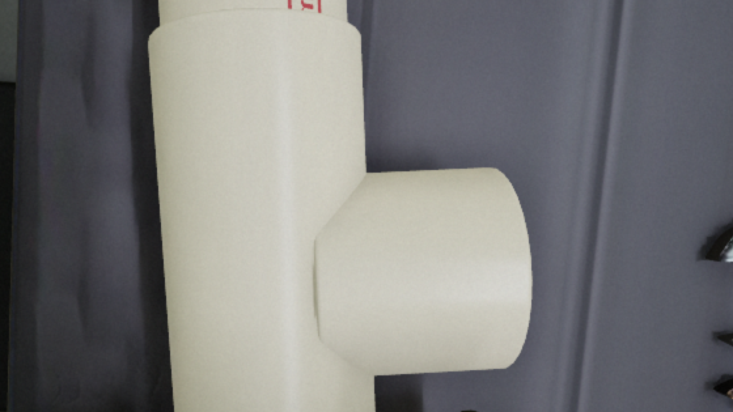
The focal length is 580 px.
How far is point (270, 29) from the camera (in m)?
0.085
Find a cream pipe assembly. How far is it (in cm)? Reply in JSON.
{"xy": [270, 315], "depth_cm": 8.8}
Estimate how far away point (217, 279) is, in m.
0.089
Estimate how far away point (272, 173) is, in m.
0.087
